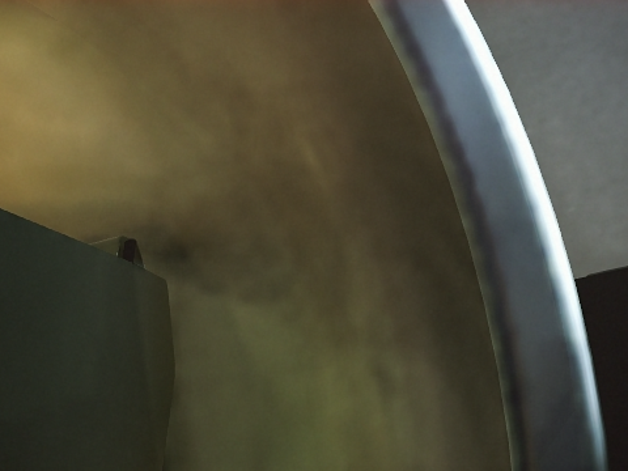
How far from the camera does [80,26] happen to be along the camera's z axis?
0.128m

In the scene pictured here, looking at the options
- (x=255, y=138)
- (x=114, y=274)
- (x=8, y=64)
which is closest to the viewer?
(x=114, y=274)

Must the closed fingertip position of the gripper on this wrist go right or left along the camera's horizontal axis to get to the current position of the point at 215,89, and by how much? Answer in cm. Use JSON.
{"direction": "left", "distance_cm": 1.7}

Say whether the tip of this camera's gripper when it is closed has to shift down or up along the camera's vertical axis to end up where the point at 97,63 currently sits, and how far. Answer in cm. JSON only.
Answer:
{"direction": "up", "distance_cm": 3.3}

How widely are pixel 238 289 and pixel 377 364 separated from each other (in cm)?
3.2

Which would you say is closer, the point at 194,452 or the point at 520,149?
the point at 520,149

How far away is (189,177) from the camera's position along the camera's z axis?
12.8cm

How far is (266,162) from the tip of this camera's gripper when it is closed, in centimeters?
3.6

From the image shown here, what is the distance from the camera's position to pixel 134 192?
0.447 feet

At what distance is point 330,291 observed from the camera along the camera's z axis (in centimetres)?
10.9

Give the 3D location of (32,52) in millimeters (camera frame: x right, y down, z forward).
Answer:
(-43, -28, 135)

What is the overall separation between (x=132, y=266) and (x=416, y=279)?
0.028 meters

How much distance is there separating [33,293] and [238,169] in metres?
0.079

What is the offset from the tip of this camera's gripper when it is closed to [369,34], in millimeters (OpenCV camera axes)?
(0, -24, -13)

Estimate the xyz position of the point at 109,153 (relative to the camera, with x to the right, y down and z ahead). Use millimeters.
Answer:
(-31, -12, 137)

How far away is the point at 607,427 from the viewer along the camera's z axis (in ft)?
0.240

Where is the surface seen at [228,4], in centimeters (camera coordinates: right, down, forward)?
(-1.0, -2.6, 10.2)

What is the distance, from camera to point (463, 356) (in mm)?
69

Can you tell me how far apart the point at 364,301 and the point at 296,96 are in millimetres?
24

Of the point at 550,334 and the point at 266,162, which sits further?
the point at 266,162

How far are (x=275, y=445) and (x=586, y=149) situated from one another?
0.065 m

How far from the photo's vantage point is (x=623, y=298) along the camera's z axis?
2.75 inches

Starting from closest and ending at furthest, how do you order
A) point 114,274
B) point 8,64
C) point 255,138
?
point 114,274 < point 255,138 < point 8,64

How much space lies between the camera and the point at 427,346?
82mm

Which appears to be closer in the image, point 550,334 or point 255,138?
point 550,334

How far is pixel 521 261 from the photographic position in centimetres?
5.9

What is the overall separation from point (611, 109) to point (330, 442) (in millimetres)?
69
